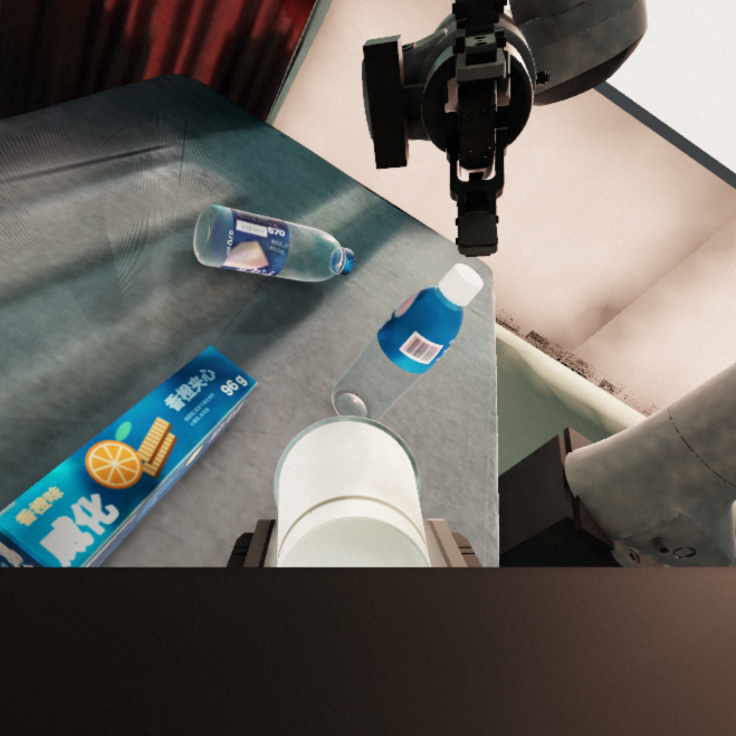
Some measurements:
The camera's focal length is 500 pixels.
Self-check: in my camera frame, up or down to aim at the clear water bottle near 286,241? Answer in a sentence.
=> In image space, the end effector points at the clear water bottle near 286,241 after moving up.
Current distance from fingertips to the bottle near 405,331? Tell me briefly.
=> Distance from the fingertips to the bottle near 405,331: 0.258 m.
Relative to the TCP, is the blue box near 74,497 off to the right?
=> nope
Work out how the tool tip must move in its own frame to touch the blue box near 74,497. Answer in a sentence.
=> Move the gripper 0.161 m left, 0.027 m down and 0.100 m forward.
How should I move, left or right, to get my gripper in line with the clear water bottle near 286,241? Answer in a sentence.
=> To line up with the clear water bottle near 286,241, the gripper must shift left.
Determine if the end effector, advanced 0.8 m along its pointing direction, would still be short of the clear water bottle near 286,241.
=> nope
